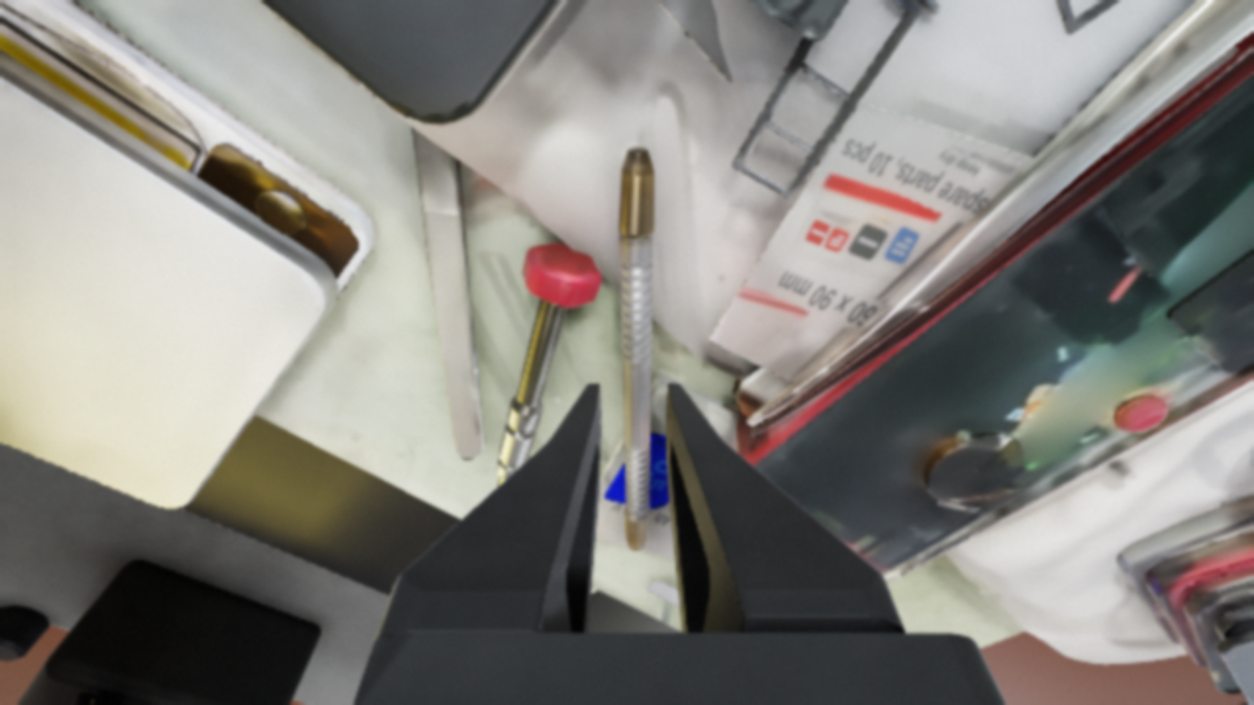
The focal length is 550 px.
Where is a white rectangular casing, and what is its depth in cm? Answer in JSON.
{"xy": [89, 63], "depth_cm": 11.0}
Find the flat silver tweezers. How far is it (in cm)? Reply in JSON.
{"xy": [453, 292], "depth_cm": 14.2}
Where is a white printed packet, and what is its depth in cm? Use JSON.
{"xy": [888, 161], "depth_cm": 10.8}
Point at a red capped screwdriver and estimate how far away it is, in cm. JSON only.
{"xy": [578, 286], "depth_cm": 12.5}
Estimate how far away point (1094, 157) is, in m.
0.10
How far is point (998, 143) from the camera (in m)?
0.11
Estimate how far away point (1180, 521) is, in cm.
17.0
